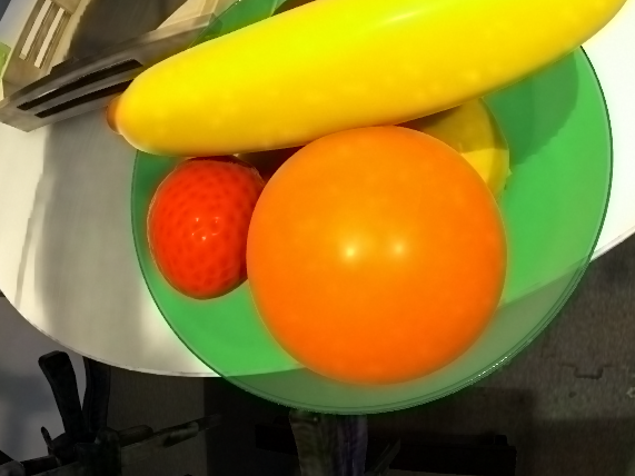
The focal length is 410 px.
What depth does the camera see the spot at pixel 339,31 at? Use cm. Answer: around 8.0 cm
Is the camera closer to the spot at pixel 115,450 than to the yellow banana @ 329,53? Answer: no
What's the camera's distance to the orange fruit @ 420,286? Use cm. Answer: around 7.8 cm
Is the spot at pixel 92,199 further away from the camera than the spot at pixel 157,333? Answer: yes
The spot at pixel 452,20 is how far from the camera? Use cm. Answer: around 7.3 cm
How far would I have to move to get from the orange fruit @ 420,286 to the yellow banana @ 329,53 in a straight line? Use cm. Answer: around 5.2 cm
